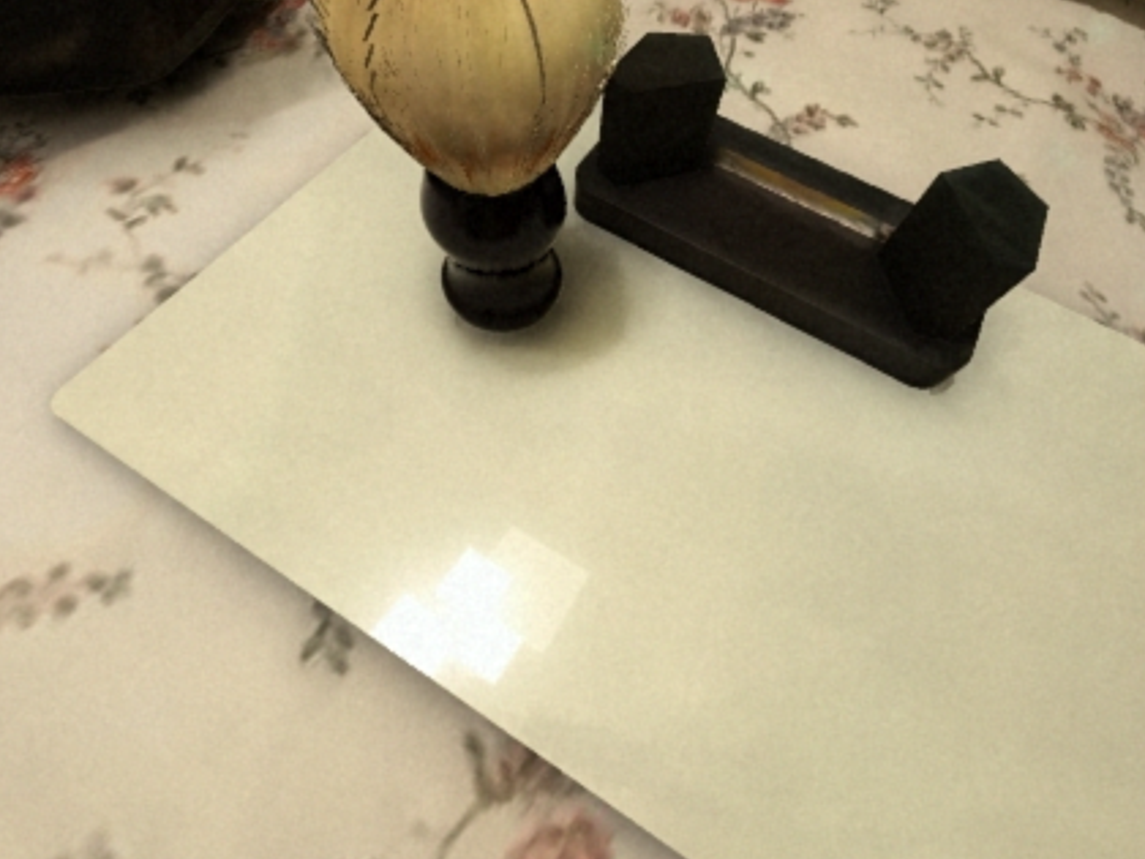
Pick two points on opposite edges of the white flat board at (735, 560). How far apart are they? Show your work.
True size ≈ 18.6 cm
Edges: (580, 782), (1011, 170)
Size in pixels = √((1011 − 580)² + (782 − 170)²) = 749 px
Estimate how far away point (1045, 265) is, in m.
0.218
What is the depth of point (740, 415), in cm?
17.0
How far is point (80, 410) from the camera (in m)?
0.154
